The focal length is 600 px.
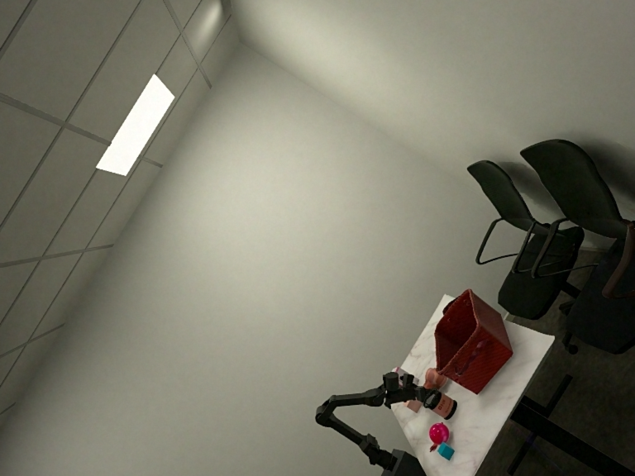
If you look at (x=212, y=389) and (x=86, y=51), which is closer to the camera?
(x=86, y=51)

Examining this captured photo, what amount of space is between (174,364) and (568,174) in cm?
270.8

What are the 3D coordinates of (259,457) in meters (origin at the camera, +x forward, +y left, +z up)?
(3.958, 0.387, -1.459)

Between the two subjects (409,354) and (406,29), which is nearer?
(406,29)

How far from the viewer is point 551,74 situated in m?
1.866

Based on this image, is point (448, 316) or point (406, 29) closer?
point (406, 29)

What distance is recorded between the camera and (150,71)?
2.594 meters

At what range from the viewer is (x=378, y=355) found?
13.079 feet

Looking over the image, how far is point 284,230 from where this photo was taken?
12.842 ft

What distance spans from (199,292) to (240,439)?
1015 mm

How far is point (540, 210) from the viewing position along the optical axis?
344.8 cm

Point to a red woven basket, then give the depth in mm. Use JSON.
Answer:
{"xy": [463, 354], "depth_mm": 2177}

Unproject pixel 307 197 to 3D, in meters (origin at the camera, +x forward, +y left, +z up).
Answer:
(3.916, 0.068, 0.264)

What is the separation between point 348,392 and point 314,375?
25.5 cm

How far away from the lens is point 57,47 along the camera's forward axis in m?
1.735

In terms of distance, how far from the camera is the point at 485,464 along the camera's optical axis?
10.929 ft

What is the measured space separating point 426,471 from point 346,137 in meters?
2.257

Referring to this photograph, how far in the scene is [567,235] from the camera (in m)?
2.992
